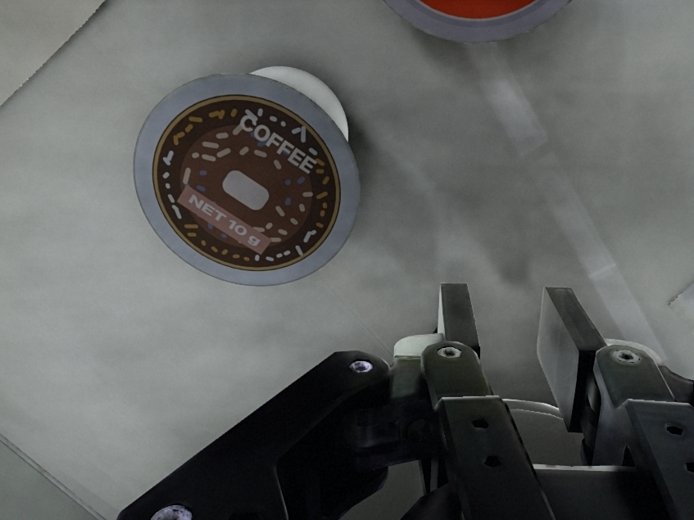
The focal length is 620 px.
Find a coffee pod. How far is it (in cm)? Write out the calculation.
Position in the image: (280, 171)
Edge pixels: (137, 197), (355, 161)
Span in the image = sqrt((355 - 137)**2 + (197 - 161)**2) = 221 px
Physical span ~ 5.0 cm
Depth = focal length * physical span / span in the image = 620 * 5.0 / 221 = 14.0 cm
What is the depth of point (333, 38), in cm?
16.7
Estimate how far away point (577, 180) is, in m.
0.184
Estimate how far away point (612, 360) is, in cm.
12.4
